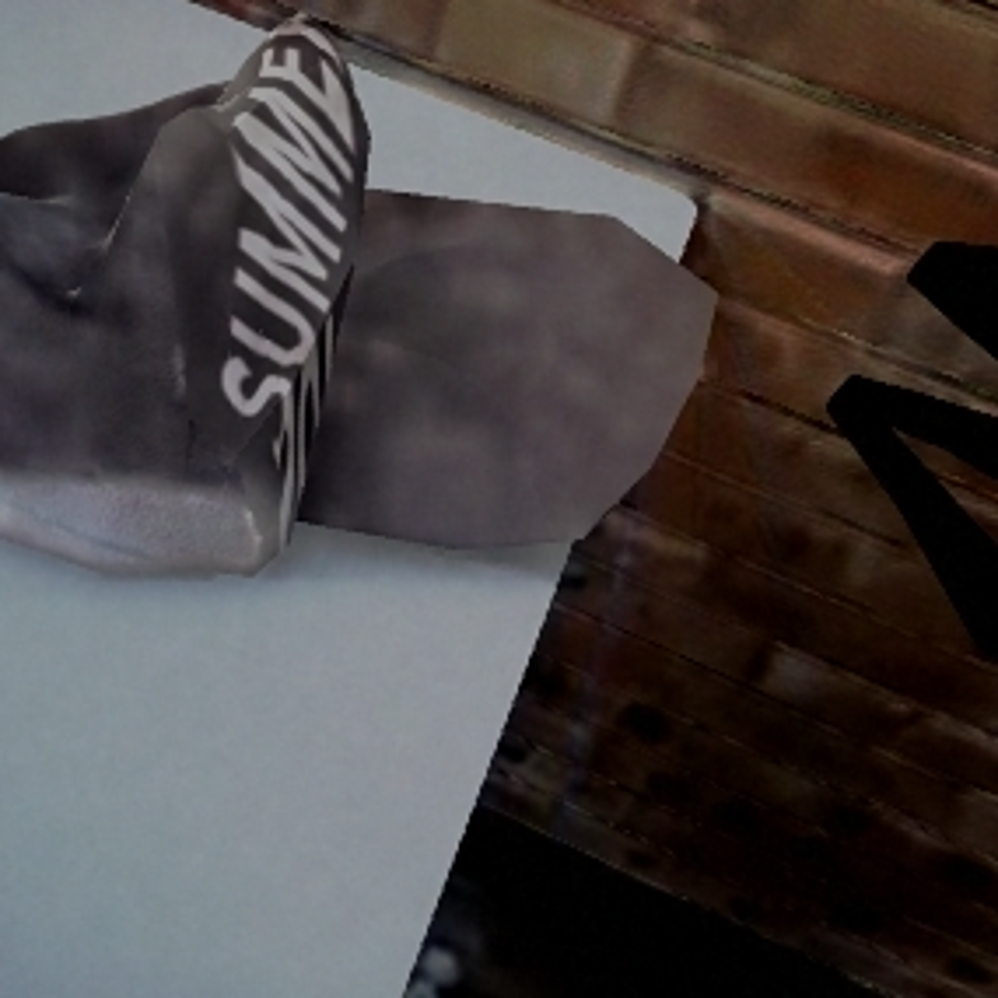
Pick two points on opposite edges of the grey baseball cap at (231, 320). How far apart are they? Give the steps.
Actual size ≈ 13.5 cm
Opposite edges: (205, 84), (260, 570)
Size in the image = √((260 − 205)² + (570 − 84)²) = 489 px
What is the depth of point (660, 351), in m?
0.27
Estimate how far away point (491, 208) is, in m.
0.30
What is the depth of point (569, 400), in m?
0.28
